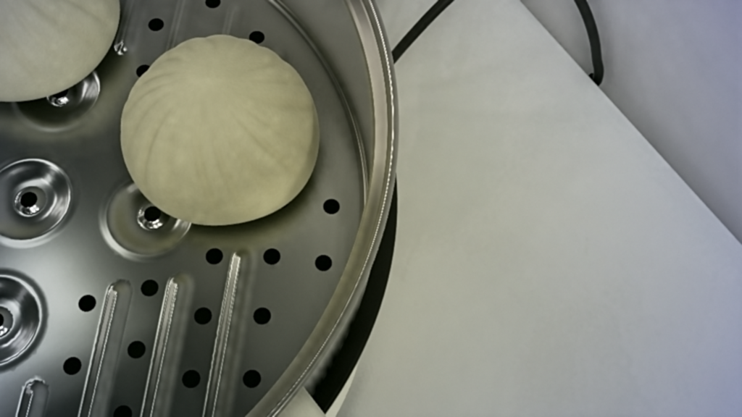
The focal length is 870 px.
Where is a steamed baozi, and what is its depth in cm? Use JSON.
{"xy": [251, 122], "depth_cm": 31.7}
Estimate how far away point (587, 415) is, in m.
0.467
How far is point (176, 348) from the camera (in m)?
0.333
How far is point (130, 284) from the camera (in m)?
0.341
